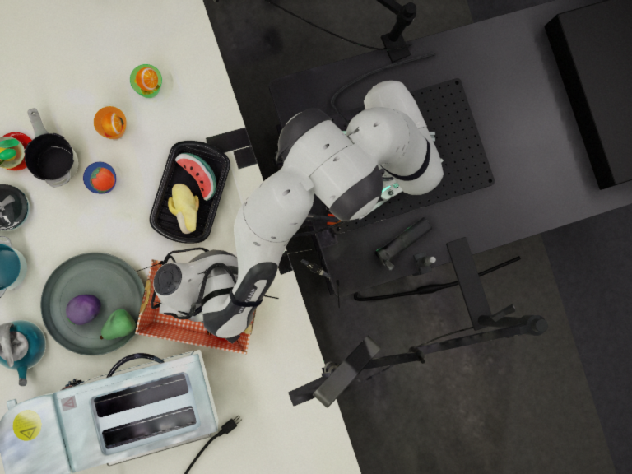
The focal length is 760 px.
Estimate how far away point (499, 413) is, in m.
2.769
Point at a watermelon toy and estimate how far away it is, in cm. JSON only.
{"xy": [201, 166], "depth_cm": 188.8}
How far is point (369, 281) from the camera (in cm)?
199.5
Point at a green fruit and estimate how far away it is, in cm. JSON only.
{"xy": [121, 322], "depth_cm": 181.5}
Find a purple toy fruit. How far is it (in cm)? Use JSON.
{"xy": [76, 313], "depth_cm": 180.5}
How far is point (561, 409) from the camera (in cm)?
279.8
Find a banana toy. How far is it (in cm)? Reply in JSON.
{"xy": [184, 200], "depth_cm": 187.0}
